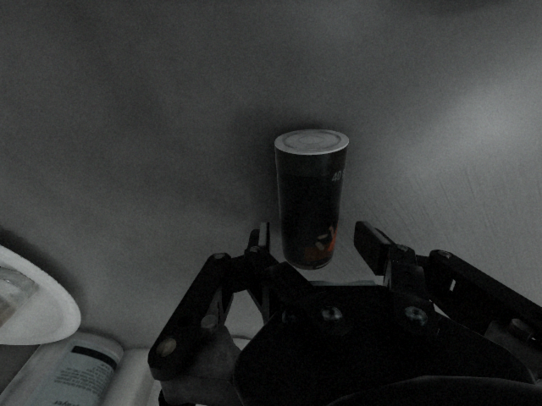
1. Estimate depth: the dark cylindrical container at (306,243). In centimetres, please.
It's 13.8 centimetres away.
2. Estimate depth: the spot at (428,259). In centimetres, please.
It's 11.4 centimetres away.
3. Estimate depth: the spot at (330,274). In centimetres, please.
It's 21.9 centimetres away.
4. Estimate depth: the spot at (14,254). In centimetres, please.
It's 17.4 centimetres away.
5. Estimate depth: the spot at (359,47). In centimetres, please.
It's 11.3 centimetres away.
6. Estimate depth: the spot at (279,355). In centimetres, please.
It's 6.3 centimetres away.
